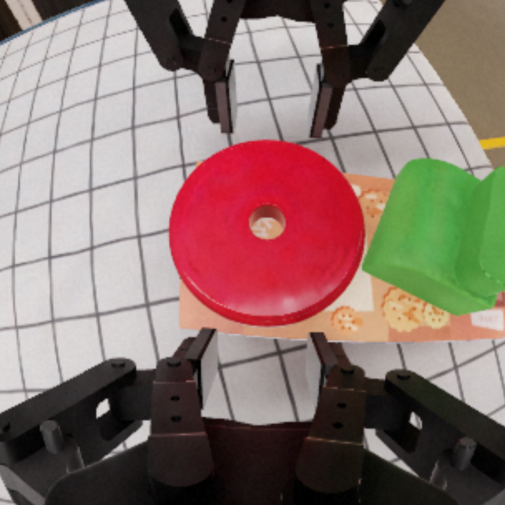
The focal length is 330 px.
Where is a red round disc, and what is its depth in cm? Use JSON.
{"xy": [304, 261], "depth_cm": 15.2}
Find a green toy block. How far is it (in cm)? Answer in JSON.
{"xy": [480, 256], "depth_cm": 11.8}
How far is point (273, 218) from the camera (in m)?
0.175
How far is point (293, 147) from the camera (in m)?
0.172
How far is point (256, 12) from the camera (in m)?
0.114
